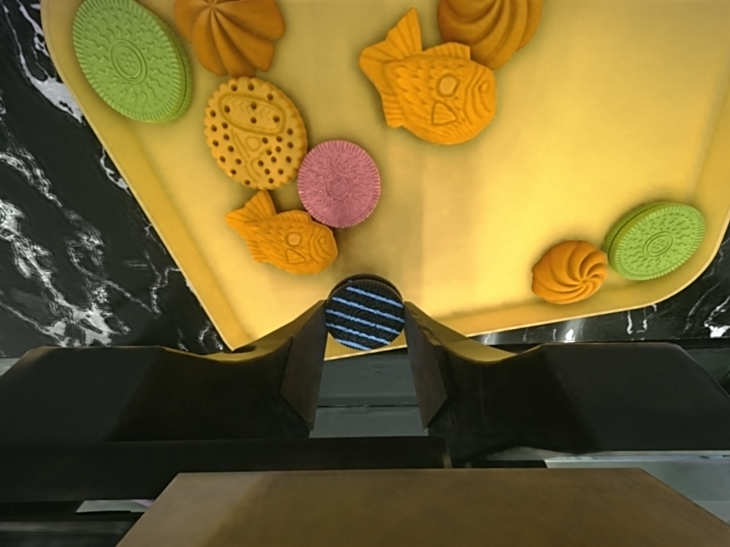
Pixel x=34, y=449 appears at a camera distance of 2.8 cm.
The straight-line distance between the pink round cookie near x=348, y=182 and the black round cookie near x=364, y=300 is 6.4 cm.
The range from the camera to the orange round cookie near x=270, y=136 is 12.1 cm.
Going straight from pixel x=512, y=101 to the orange swirl cookie near x=560, y=273 covers 9.7 cm.
In this image, the depth of the orange swirl cookie near x=560, y=273 is roughly 14.4 cm.
Seen from the camera, the black round cookie near x=364, y=300 lies at a depth of 13.4 cm.
Relative to the camera, the green round cookie near x=136, y=63 sits at a depth of 11.2 cm.
